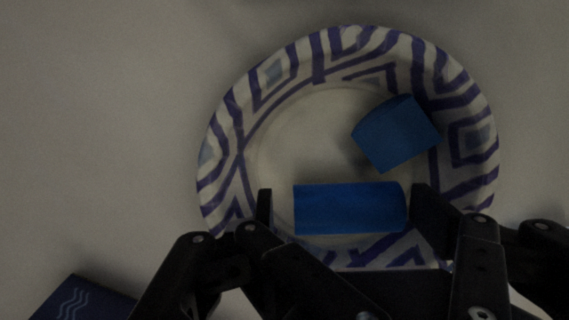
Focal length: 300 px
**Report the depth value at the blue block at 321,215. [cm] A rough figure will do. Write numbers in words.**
Sixteen centimetres

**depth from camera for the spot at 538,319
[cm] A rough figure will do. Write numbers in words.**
Seven centimetres

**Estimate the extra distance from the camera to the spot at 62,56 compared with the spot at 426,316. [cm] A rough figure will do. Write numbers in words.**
Nine centimetres

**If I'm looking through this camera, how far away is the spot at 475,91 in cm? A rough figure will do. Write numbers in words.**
Fourteen centimetres

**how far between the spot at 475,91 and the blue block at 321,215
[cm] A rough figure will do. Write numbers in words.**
Nine centimetres

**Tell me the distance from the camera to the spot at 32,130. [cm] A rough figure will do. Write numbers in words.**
Eighteen centimetres

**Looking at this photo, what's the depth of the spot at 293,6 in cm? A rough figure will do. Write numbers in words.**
Sixteen centimetres

